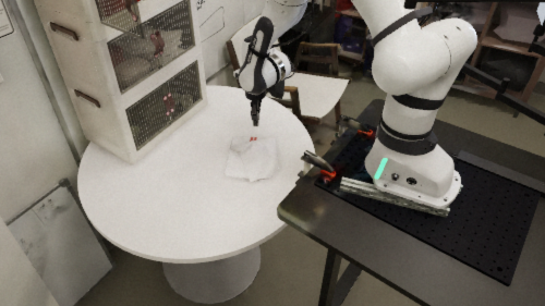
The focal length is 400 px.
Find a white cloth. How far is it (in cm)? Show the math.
Position in the image: (262, 153)
Edges: (227, 158), (277, 160)
Apparent span = sqrt((277 - 227)**2 + (160 - 158)**2) = 50 px
Actual span ~ 18.7 cm
Distance = focal length * actual span / apparent span = 400 * 18.7 / 50 = 149.6 cm
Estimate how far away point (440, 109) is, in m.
2.803
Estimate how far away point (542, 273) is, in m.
0.852
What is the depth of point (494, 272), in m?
0.851
